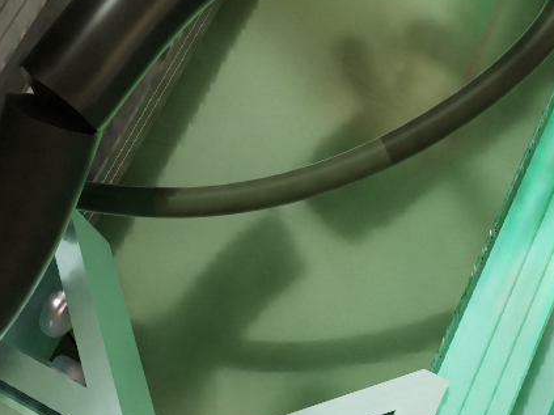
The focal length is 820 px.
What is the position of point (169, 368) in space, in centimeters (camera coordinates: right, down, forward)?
(-2.5, 3.8, 19.2)

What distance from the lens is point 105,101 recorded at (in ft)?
0.428

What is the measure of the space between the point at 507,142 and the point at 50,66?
0.394 ft

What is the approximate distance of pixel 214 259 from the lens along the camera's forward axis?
0.656 feet

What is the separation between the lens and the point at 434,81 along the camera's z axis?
211mm

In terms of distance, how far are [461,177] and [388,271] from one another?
3.0cm

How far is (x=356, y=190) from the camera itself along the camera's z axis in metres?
0.203

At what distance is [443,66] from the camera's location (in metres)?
0.212

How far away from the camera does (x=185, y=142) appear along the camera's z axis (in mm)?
210

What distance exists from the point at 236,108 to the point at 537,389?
0.099 metres

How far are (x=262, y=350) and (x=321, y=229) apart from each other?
0.032m

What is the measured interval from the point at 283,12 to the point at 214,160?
0.150ft

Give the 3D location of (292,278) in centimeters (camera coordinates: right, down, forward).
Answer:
(0.4, 1.7, 19.7)

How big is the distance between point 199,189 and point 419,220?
6.8 cm

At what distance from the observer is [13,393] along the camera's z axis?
16.4 centimetres

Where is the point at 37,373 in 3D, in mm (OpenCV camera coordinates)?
(-47, 33, 159)

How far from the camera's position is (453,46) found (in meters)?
0.213

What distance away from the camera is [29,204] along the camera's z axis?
0.130 meters
